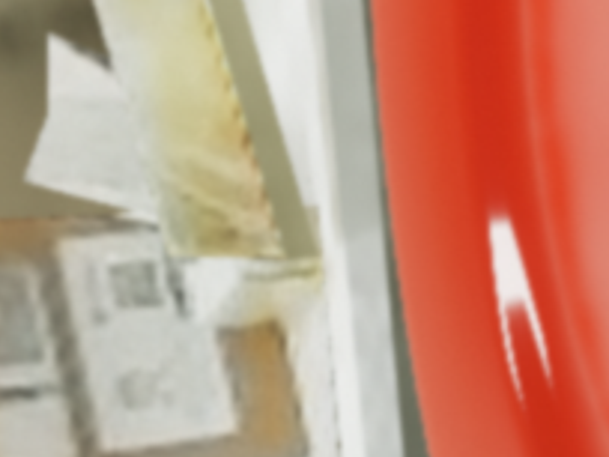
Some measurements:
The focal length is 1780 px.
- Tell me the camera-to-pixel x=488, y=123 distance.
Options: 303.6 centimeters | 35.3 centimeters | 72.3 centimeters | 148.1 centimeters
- 35.3 centimeters
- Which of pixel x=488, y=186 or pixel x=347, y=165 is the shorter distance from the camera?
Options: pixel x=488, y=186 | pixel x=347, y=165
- pixel x=488, y=186
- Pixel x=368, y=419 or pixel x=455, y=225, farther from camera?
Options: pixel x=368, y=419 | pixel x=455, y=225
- pixel x=368, y=419
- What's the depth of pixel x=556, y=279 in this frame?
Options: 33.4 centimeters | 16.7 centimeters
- 33.4 centimeters
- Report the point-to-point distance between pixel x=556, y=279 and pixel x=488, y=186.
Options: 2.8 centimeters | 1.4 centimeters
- 2.8 centimeters
